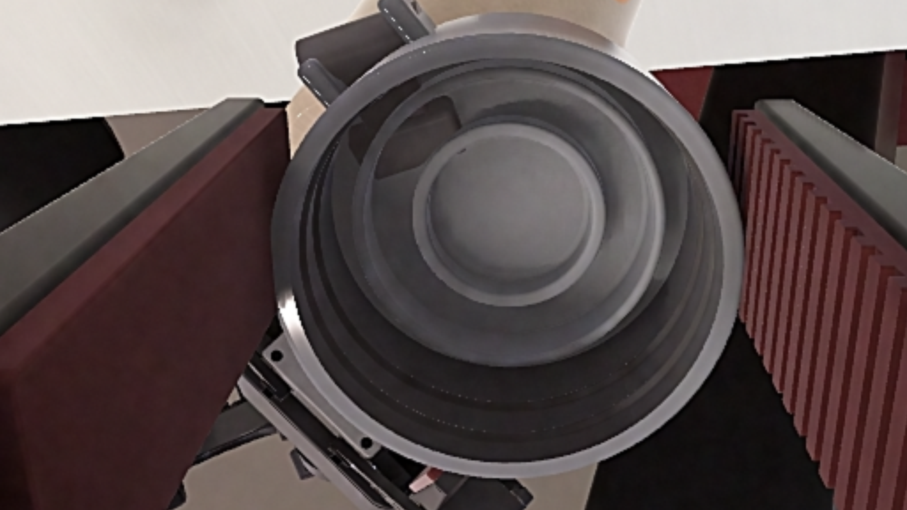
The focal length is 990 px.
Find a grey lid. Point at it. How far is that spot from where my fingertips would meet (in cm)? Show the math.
Where the fingertips would meet: pixel (509, 189), depth: about 12.3 cm
Grey lid: pixel (457, 323), depth: about 14.2 cm
Ahead = object depth - fingertip depth = 14.2 - 12.3 = 1.9 cm
Right of the fingertips: about -0.8 cm
Down from the fingertips: about 1.8 cm
Distance = sqrt(ahead^2 + right^2 + down^2) = sqrt(1.9^2 + (-0.8)^2 + 1.8^2) = 2.7 cm
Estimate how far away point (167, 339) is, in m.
0.078
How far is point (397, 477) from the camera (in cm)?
35.2
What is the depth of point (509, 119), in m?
0.128
